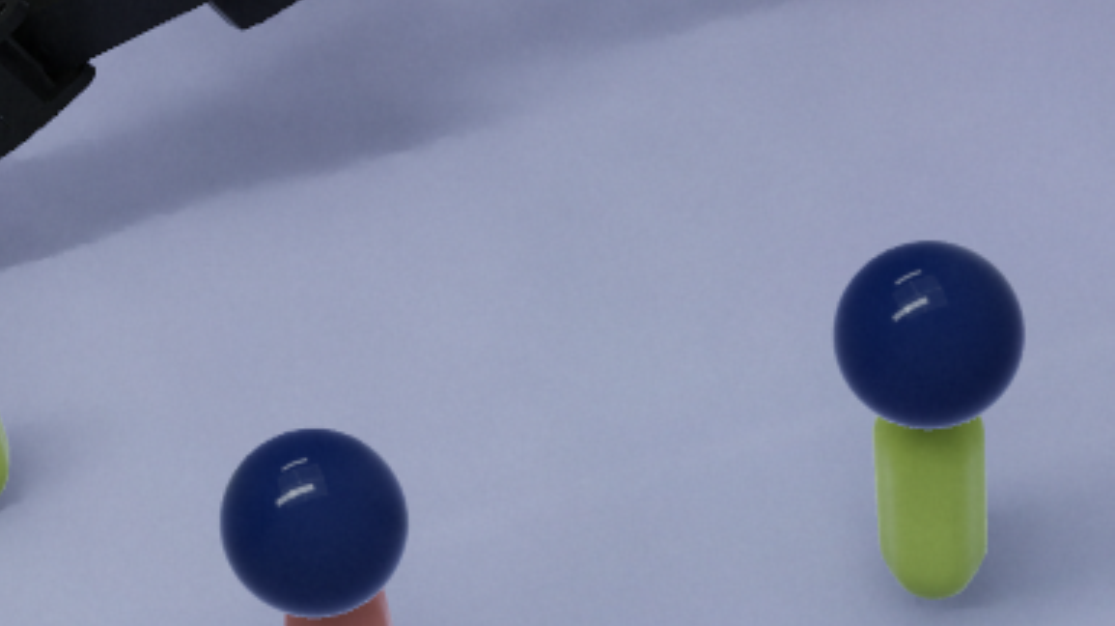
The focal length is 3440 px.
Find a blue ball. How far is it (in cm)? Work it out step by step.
Position in the image: (317, 511)
Edge pixels: (220, 523), (407, 523)
Size in the image = 407 - 220 = 187 px
Physical size ≈ 3.4 cm
Distance = focal length * physical size / size in the image = 3440 * 3.4 / 187 = 62.5 cm
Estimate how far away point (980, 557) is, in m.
0.674
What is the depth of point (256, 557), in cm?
61.9
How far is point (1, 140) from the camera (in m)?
0.757
